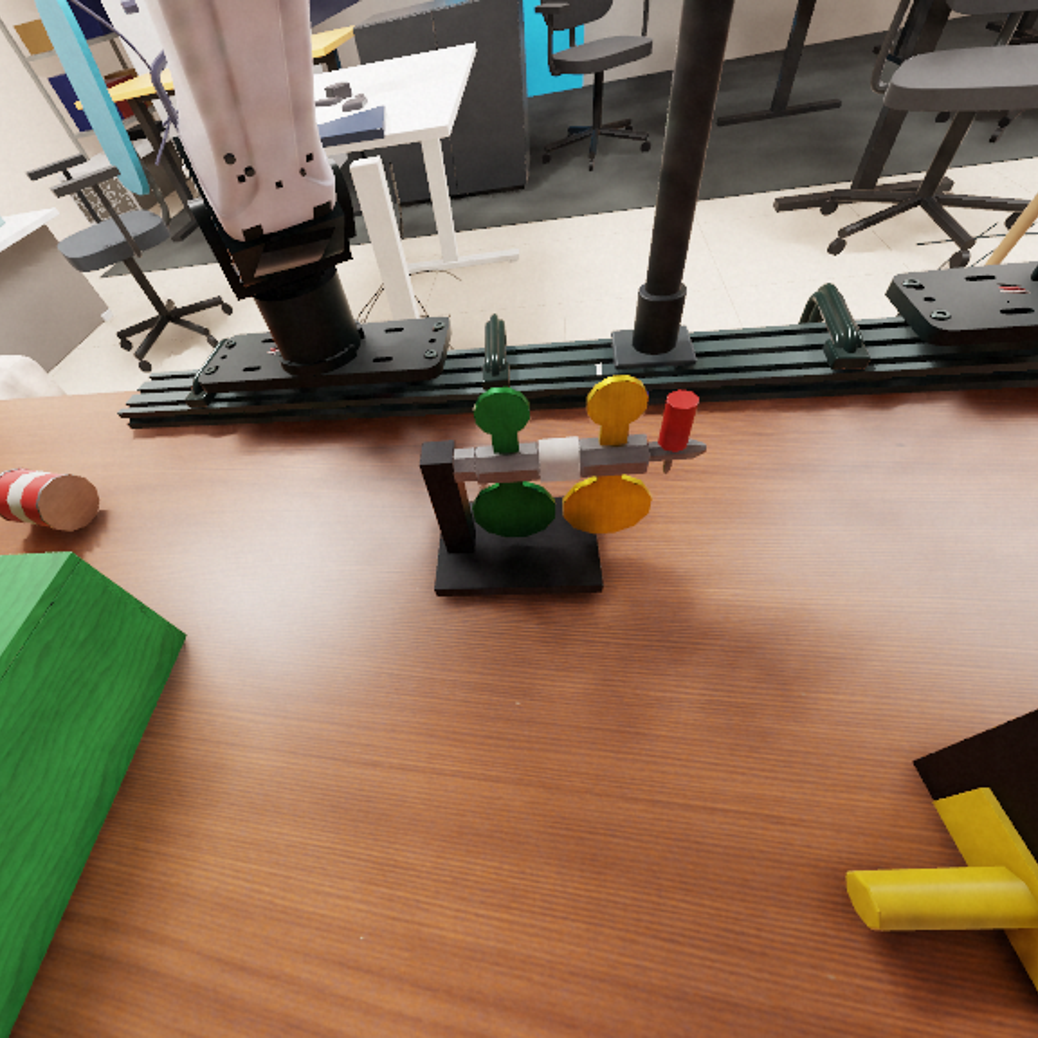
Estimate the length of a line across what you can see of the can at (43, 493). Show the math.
Physical size ≈ 3.8 cm
Opposite edges: (39, 524), (47, 472)
Size in the image = sqrt((47 - 39)^2 + (524 - 472)^2) = 53 px
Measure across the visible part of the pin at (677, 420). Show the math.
Physical size ≈ 2.6 cm
Opposite edges: (670, 450), (685, 391)
Size in the image = sqrt((685 - 670)^2 + (450 - 391)^2) = 61 px
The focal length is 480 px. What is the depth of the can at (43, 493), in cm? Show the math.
Distance from the camera = focal length * physical size / size in the image = 480 * 3.8 / 53 = 34.4 cm
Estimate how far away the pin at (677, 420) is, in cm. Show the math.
Distance from the camera = focal length * physical size / size in the image = 480 * 2.6 / 61 = 20.5 cm
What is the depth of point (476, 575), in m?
0.269
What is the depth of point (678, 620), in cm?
24.3
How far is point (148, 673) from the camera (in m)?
0.257
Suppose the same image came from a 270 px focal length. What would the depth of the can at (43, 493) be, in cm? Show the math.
Distance from the camera = focal length * physical size / size in the image = 270 * 3.8 / 53 = 19.4 cm
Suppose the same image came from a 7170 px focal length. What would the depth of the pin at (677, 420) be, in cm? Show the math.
Distance from the camera = focal length * physical size / size in the image = 7170 * 2.6 / 61 = 305.6 cm
